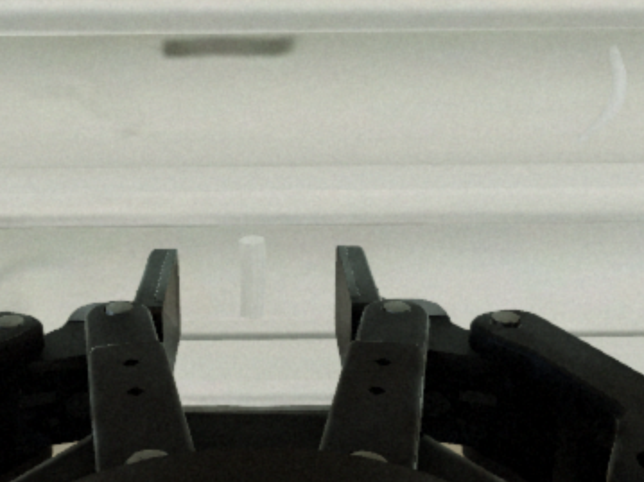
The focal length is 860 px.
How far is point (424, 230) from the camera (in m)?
0.209
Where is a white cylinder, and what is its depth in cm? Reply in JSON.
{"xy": [253, 271], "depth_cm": 20.5}
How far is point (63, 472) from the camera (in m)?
0.110
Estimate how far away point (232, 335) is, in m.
0.217
